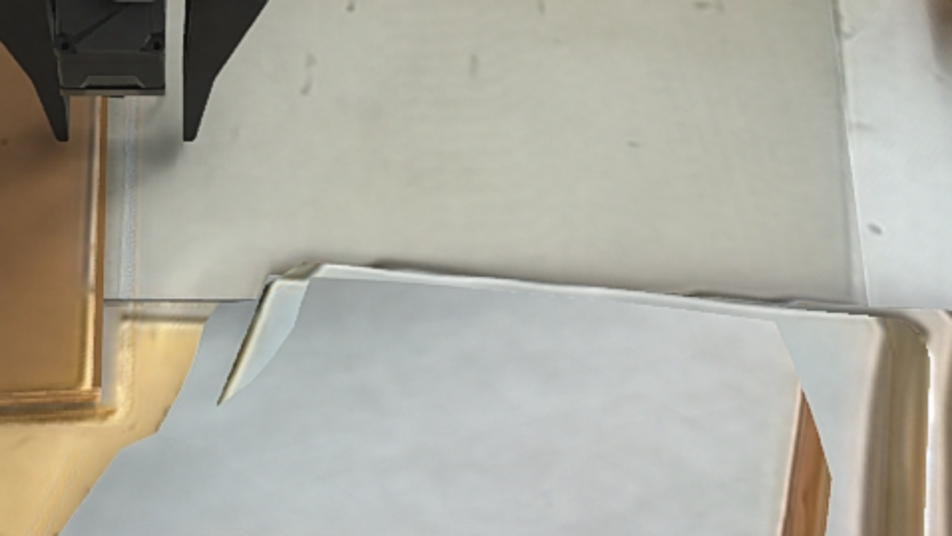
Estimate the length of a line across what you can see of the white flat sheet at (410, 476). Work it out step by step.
Actual span ~ 17.8 cm
Edge pixels: (102, 476), (830, 476)
Apparent span = 830 - 102 = 728 px
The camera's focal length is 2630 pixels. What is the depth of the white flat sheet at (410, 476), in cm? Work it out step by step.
Distance = focal length * actual span / apparent span = 2630 * 17.8 / 728 = 64.3 cm
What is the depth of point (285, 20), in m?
0.80
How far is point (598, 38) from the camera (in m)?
0.79
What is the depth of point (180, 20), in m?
0.80
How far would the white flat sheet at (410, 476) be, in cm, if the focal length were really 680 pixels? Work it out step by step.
Distance = focal length * actual span / apparent span = 680 * 17.8 / 728 = 16.6 cm
